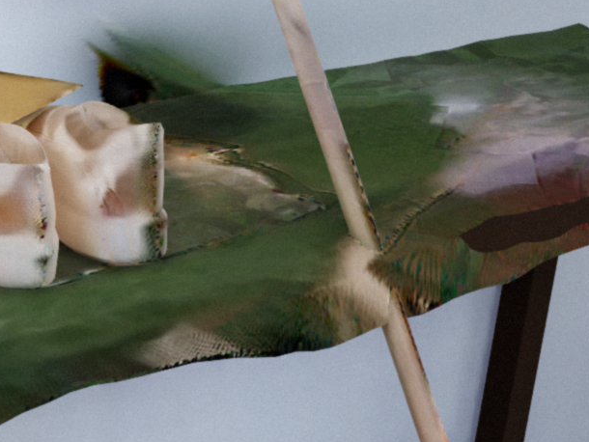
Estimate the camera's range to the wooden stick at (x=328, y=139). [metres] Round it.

About 1.8 m

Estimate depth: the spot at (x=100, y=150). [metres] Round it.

About 1.7 m

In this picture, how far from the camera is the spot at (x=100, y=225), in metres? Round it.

About 1.7 m

